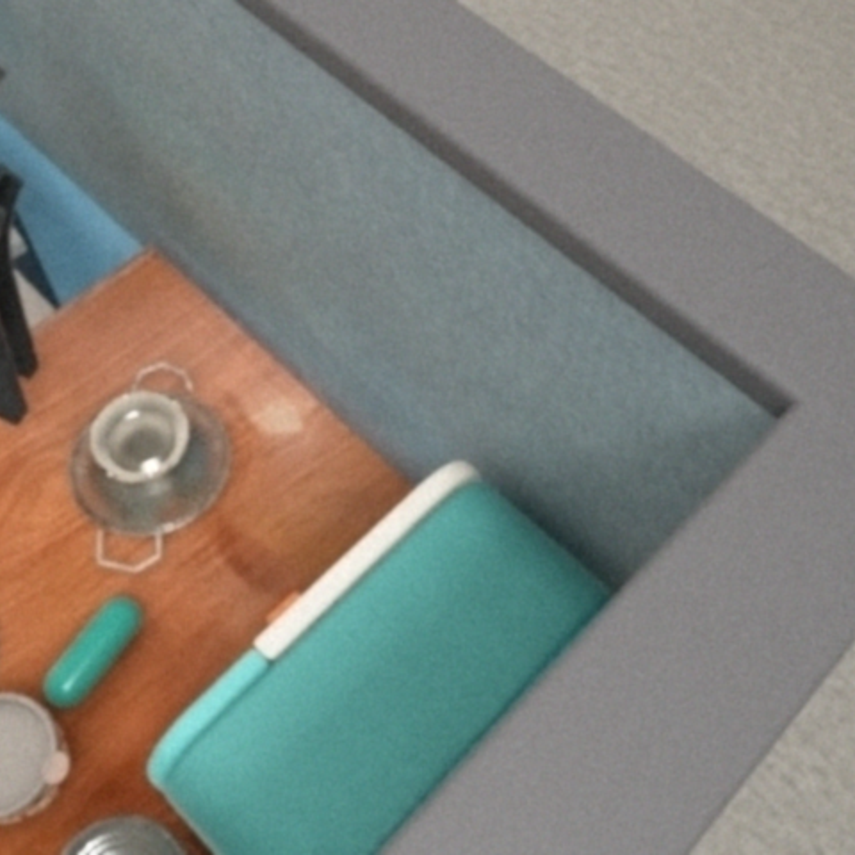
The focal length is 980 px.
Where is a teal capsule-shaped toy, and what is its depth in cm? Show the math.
Pixel: (72, 667)
Endpoints: (52, 703), (133, 602)
Apparent size = √((133 − 52)² + (703 − 602)²) = 129 px
Actual size ≈ 7.2 cm
Distance from the camera = focal length × actual size ÷ apparent size = 980 × 7.2 ÷ 129 = 54.7 cm
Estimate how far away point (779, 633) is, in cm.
29.2
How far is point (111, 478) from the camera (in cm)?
62.4
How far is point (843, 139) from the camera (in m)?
1.91
